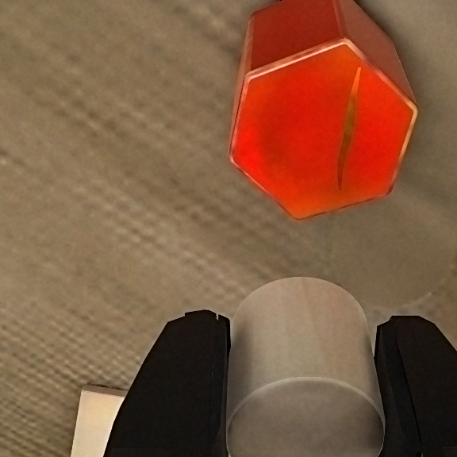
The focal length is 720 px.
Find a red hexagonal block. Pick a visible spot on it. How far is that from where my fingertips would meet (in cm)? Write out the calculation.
Where the fingertips would meet: pixel (300, 356), depth: about 14.8 cm
Red hexagonal block: pixel (310, 94), depth: about 14.5 cm
Forward = object depth - fingertip depth = 14.5 - 14.8 = -0.3 cm
Right of the fingertips: about 0.2 cm
Down from the fingertips: about -5.3 cm
Total distance = sqrt(forward^2 + right^2 + down^2) = sqrt((-0.3)^2 + 0.2^2 + (-5.3)^2) = 5.3 cm
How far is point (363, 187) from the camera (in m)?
0.157
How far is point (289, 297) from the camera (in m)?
0.141
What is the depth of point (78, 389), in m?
0.253
